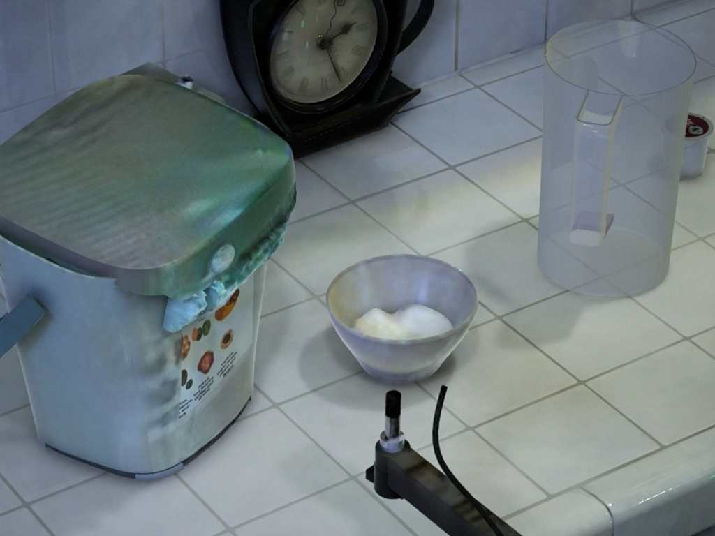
what's the real distance the surface at 119,507 to the bowl at pixel 364,306
[cm] A rough figure will do. Answer in JSON.
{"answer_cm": 30}
Which is the more faraway one, the green-lidded container at pixel 99,310 or the translucent plastic pitcher at pixel 592,75? Answer in JSON.
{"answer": "translucent plastic pitcher"}
Quick one: depth of the surface at 699,249, in cm? A rough figure will do. Answer in JSON.
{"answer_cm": 209}
Need the closer of the surface at 512,292 and the surface at 80,356 to the camera. Answer in JSON.
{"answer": "surface at 80,356"}
What's the range from the camera to the bowl at pixel 364,306, in cm? A rough figure will do. Answer in JSON.
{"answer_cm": 196}
Depth estimate for the surface at 119,507, please. [cm] A rough figure will do. Answer in JSON.
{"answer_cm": 178}
